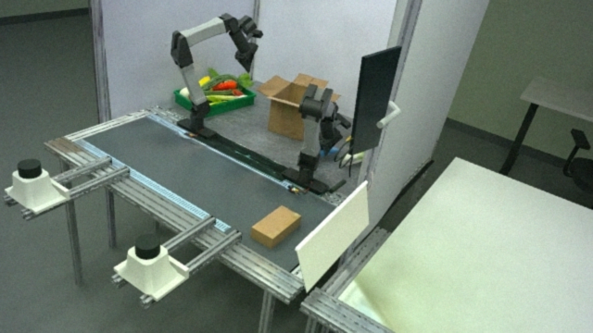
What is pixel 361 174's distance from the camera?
1.506m

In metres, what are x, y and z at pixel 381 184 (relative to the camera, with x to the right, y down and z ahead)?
(0.316, 0.067, 1.731)

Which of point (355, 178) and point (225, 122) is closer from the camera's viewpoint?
point (355, 178)

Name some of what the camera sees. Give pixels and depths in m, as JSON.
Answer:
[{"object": "green plastic basket", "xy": [239, 104], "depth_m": 2.443}]

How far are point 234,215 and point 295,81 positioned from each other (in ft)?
3.189

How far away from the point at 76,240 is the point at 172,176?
670mm

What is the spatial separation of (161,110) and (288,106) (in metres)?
0.646

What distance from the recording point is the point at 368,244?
1.648 m

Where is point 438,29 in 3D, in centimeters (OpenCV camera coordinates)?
(49.0, -47.4, 159.9)

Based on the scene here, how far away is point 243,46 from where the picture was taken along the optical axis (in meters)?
2.063

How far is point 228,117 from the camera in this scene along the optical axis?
2358 millimetres

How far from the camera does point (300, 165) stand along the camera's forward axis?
6.151 feet

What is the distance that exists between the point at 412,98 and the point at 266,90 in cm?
81.2

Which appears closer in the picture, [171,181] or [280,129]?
[171,181]

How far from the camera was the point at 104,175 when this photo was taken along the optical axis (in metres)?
1.718

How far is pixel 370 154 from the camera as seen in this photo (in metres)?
1.396

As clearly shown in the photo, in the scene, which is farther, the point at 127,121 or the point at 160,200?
the point at 127,121

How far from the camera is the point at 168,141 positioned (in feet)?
6.749
